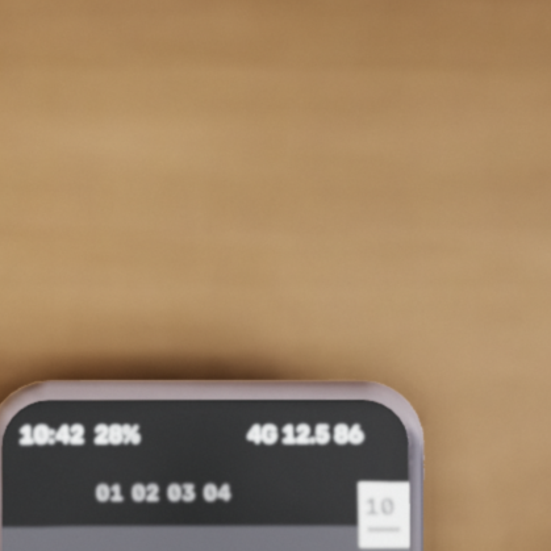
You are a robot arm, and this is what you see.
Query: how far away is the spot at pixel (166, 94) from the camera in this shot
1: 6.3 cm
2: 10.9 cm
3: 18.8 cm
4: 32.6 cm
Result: 3
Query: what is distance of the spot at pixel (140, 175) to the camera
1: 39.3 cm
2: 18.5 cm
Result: 2
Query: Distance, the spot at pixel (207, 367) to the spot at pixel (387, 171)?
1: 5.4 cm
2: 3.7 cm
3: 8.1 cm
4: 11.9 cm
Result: 1
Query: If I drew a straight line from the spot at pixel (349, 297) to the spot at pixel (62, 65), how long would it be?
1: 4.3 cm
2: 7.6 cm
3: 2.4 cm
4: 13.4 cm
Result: 2
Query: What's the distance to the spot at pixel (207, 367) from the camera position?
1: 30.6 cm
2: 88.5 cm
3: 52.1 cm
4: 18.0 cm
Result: 4
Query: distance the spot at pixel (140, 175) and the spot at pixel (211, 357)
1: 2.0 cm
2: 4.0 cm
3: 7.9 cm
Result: 2
